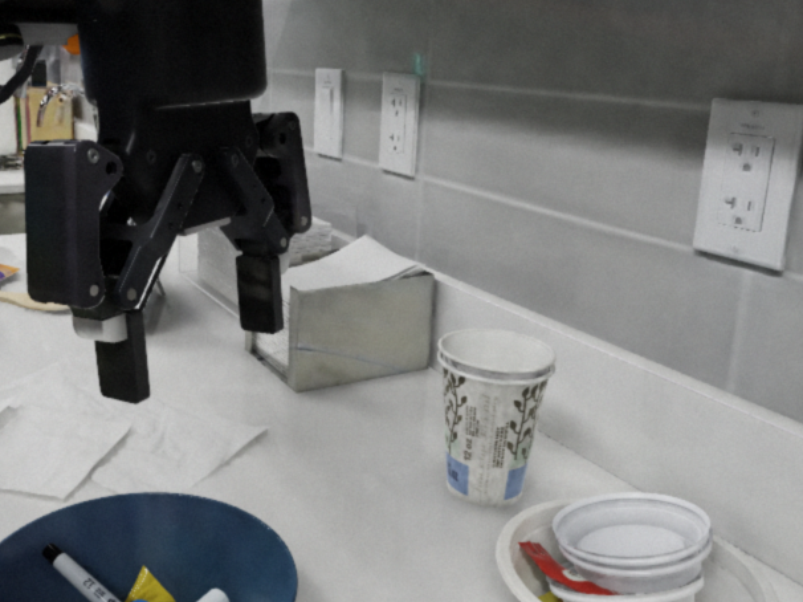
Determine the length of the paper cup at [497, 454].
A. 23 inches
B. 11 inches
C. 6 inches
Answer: C. 6 inches
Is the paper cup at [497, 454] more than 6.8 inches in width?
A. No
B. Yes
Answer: A. No
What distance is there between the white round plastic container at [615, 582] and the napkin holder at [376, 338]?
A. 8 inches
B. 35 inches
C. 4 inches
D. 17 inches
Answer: D. 17 inches
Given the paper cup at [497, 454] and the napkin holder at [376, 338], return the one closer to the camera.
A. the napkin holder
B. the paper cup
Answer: B. the paper cup
